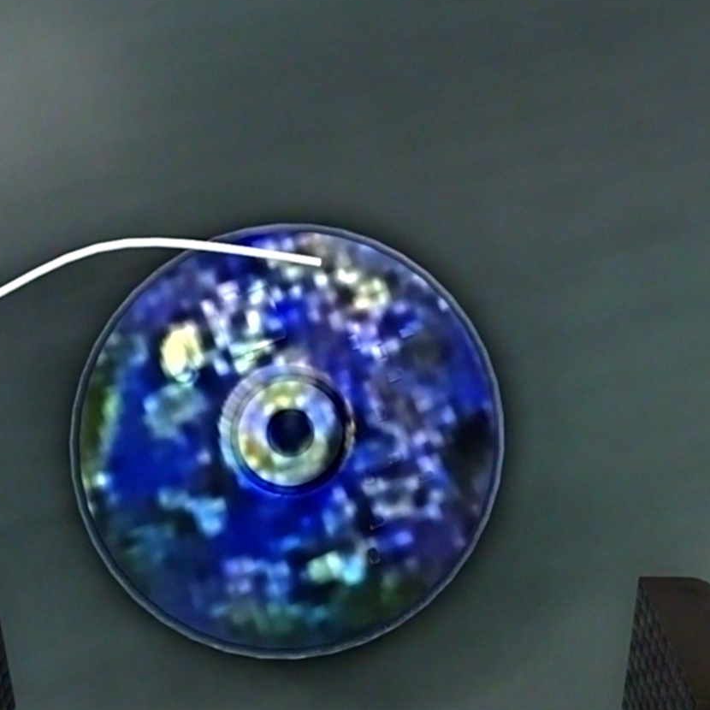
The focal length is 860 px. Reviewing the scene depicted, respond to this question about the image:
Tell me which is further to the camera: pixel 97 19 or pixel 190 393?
pixel 97 19

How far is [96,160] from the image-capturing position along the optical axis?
0.525 feet

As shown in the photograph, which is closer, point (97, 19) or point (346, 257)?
point (346, 257)

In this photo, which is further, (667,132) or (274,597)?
(667,132)

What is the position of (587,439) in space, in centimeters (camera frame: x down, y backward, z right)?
(1.5, -14.8, 4.0)

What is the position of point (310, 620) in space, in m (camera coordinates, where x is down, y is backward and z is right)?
(0.038, -0.125, -0.006)

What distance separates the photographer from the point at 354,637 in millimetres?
124

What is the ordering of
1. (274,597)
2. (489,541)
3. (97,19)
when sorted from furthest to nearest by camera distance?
(97,19) > (489,541) > (274,597)

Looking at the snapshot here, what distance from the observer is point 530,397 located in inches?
5.90

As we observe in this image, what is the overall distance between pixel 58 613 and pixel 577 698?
87 millimetres

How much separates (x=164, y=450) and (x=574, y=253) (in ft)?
0.262

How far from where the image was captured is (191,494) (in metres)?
0.128

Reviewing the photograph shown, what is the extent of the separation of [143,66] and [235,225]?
3.7cm

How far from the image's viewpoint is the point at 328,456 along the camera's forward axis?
5.28 inches

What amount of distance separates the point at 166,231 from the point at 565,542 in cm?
8.9

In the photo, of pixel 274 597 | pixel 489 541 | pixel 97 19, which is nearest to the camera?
pixel 274 597

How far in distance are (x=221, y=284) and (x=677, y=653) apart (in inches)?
3.29

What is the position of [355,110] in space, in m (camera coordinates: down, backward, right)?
(-0.046, -0.161, 0.000)

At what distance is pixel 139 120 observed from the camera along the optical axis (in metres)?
0.161

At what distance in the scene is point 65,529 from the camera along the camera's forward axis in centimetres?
14.7

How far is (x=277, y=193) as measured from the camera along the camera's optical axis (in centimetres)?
15.8

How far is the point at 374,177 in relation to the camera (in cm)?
15.8

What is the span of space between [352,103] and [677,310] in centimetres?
7.1
